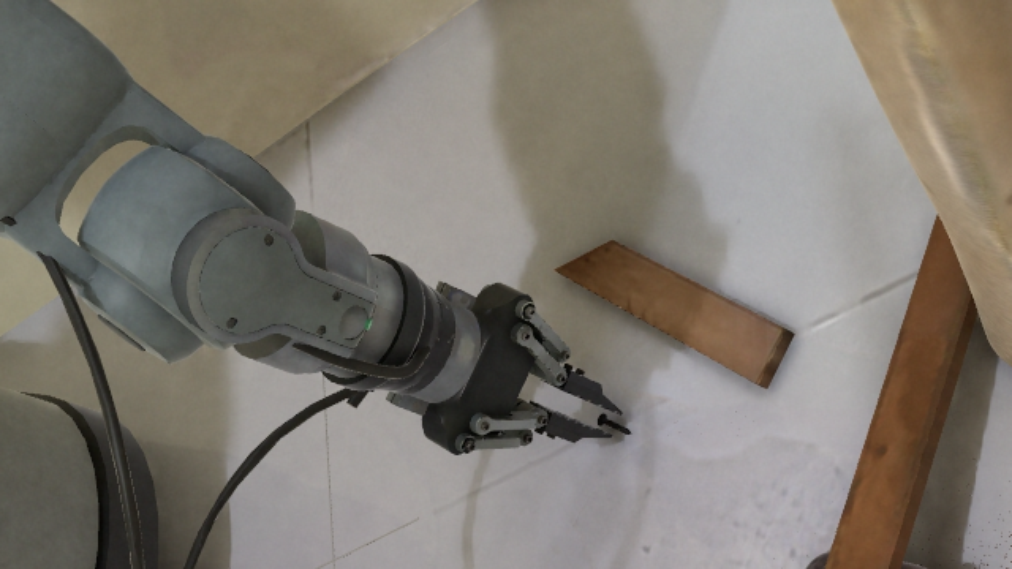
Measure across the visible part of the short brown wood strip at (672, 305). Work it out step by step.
Actual size: about 3.3 cm
Endpoints: (660, 330), (687, 278)
Apparent size = sqrt((687 - 660)^2 + (330 - 278)^2) = 59 px
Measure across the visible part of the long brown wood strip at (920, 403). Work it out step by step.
Actual size: about 3.5 cm
Endpoints: (881, 391), (947, 412)
Apparent size = sqrt((947 - 881)^2 + (412 - 391)^2) = 69 px
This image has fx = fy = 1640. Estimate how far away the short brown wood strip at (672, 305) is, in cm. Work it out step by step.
Distance from the camera = focal length * actual size / apparent size = 1640 * 3.3 / 59 = 91.7 cm
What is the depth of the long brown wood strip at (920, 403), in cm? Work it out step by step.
Distance from the camera = focal length * actual size / apparent size = 1640 * 3.5 / 69 = 83.2 cm
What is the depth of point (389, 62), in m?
1.226
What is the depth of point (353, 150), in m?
1.221
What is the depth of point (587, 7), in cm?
109.1
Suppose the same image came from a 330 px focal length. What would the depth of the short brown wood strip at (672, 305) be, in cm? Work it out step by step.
Distance from the camera = focal length * actual size / apparent size = 330 * 3.3 / 59 = 18.5 cm
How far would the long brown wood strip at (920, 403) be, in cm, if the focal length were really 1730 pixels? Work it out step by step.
Distance from the camera = focal length * actual size / apparent size = 1730 * 3.5 / 69 = 87.8 cm
